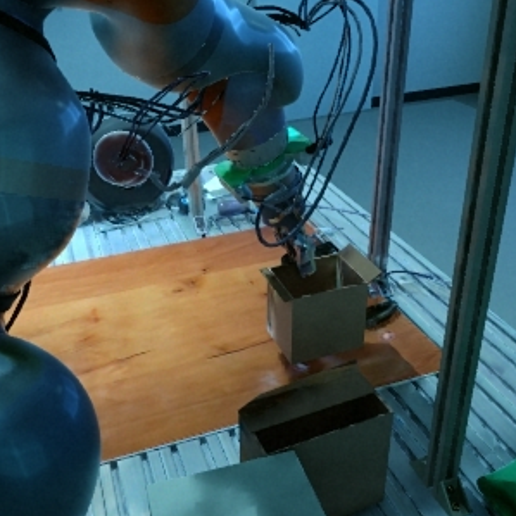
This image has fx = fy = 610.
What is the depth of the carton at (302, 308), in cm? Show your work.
True size ≈ 17.2 cm
Edges: (267, 318), (367, 292)
Apparent size = √((367 - 267)² + (318 - 292)²) = 103 px
Depth = focal length × true size / apparent size = 610 × 17.2 / 103 = 101.9 cm
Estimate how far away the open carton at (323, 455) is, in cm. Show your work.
True size ≈ 18.2 cm
Edges: (296, 381), (345, 515)
Apparent size = √((345 - 296)² + (515 - 381)²) = 143 px
Depth = focal length × true size / apparent size = 610 × 18.2 / 143 = 77.6 cm
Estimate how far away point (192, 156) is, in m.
1.447
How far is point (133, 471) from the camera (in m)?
0.869
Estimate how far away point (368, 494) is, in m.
0.788
